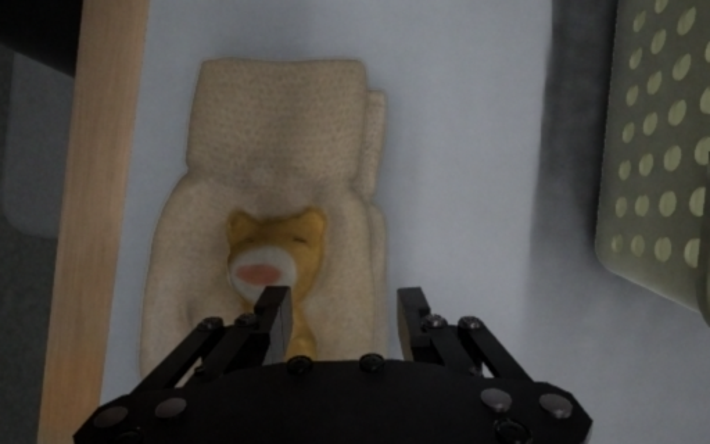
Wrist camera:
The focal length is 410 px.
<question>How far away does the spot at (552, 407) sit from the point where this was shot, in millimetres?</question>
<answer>I'd say 73 millimetres.</answer>
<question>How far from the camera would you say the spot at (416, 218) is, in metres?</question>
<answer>Around 0.194 metres.</answer>
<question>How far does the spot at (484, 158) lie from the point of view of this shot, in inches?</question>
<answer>Roughly 7.5 inches.</answer>
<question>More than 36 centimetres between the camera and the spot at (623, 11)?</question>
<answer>No</answer>
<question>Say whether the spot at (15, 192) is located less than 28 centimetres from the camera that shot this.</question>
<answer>No</answer>
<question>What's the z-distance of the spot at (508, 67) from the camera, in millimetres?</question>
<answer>Around 190 millimetres.</answer>
